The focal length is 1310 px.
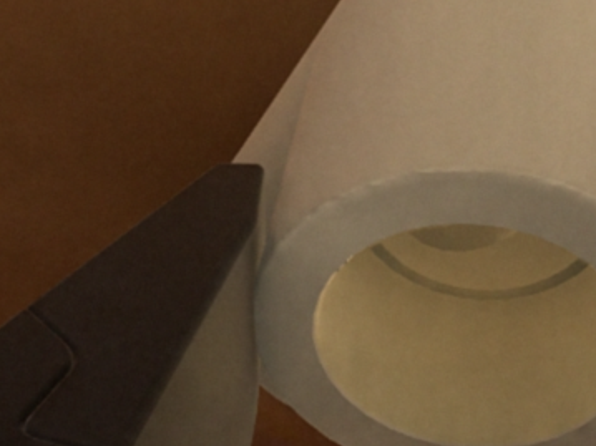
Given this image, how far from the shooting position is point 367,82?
0.099m

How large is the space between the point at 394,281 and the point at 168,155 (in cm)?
5.3

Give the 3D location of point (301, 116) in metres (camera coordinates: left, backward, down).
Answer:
(0.000, -0.108, -0.009)

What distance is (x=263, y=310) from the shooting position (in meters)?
0.098

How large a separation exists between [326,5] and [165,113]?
0.91 inches

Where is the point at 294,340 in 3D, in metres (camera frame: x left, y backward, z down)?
(0.000, -0.099, 0.009)

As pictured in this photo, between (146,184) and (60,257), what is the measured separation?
15 mm

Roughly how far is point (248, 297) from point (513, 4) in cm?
3.1

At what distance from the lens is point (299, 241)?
93 millimetres

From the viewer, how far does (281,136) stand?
0.118 metres

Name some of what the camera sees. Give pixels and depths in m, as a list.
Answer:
- pipe elbow (412,274): 0.115 m

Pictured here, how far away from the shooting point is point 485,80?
94 millimetres

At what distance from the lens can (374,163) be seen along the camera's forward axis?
0.294 feet

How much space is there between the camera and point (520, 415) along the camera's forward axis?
10.5cm

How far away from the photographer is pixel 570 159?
8.8 centimetres
